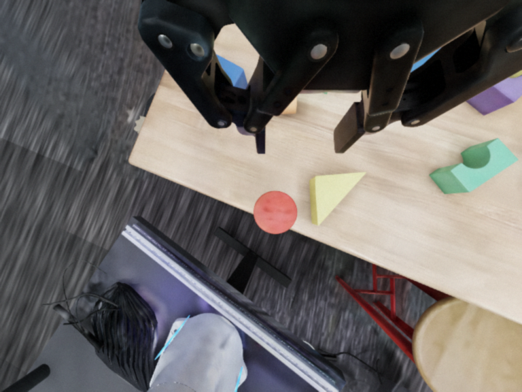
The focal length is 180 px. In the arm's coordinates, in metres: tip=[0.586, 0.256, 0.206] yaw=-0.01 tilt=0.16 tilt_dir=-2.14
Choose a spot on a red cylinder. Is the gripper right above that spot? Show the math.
Red cylinder: pixel (268, 211)
Where the gripper would land: (289, 174)
Offset right in the image ≈ -0.026 m
Offset up in the image ≈ -0.058 m
Image right, in the arm's axes = (cos(yaw), sin(yaw)) = (cos(-0.01), sin(-0.01)) = (1.000, -0.010)
Image up, in the arm's axes = (-sin(yaw), cos(yaw)) = (0.010, 1.000)
Move = offset right * image right + offset up * image up = -0.026 * (1.000, -0.010) + (-0.058) * (0.010, 1.000) = (-0.027, -0.058) m
Goal = tip + move = (0.586, 0.256) + (-0.027, -0.058) = (0.559, 0.198) m
Distance to move = sqrt((-0.027)^2 + (-0.058)^2) = 0.064 m
Lined up (within 0.02 m)? 0.064 >= 0.02, so no
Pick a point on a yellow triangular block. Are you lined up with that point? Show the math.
Yellow triangular block: pixel (341, 185)
Where the gripper would land: (289, 174)
Offset right in the image ≈ 0.072 m
Offset up in the image ≈ -0.023 m
Image right, in the arm's axes = (cos(yaw), sin(yaw)) = (cos(-0.01), sin(-0.01)) = (1.000, -0.010)
Image up, in the arm's axes = (-sin(yaw), cos(yaw)) = (0.010, 1.000)
Move = offset right * image right + offset up * image up = 0.072 * (1.000, -0.010) + (-0.023) * (0.010, 1.000) = (0.072, -0.024) m
Goal = tip + move = (0.586, 0.256) + (0.072, -0.024) = (0.658, 0.232) m
Distance to move = sqrt(0.072^2 + (-0.024)^2) = 0.076 m
Lined up (within 0.02 m)? 0.076 >= 0.02, so no
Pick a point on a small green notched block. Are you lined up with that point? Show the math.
Small green notched block: pixel (497, 160)
Where the gripper would land: (289, 174)
Offset right in the image ≈ 0.273 m
Offset up in the image ≈ 0.009 m
Image right, in the arm's axes = (cos(yaw), sin(yaw)) = (cos(-0.01), sin(-0.01)) = (1.000, -0.010)
Image up, in the arm's axes = (-sin(yaw), cos(yaw)) = (0.010, 1.000)
Move = offset right * image right + offset up * image up = 0.273 * (1.000, -0.010) + 0.009 * (0.010, 1.000) = (0.273, 0.006) m
Goal = tip + move = (0.586, 0.256) + (0.273, 0.006) = (0.859, 0.262) m
Distance to move = sqrt(0.273^2 + 0.006^2) = 0.273 m
Lined up (within 0.02 m)? 0.273 >= 0.02, so no
